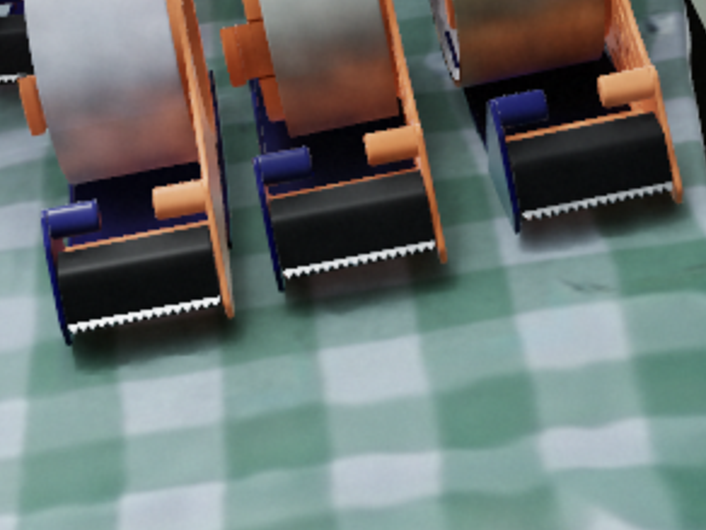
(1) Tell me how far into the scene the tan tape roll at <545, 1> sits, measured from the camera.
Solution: 78.0 centimetres
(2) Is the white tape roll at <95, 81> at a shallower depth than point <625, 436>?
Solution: No
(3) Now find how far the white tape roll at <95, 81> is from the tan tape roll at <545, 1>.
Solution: 15.7 centimetres
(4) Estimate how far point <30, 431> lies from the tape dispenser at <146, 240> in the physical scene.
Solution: 7.4 centimetres
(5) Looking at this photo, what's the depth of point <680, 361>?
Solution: 69.0 centimetres
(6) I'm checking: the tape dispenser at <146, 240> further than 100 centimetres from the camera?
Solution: No
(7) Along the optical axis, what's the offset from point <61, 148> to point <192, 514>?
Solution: -11.4 centimetres
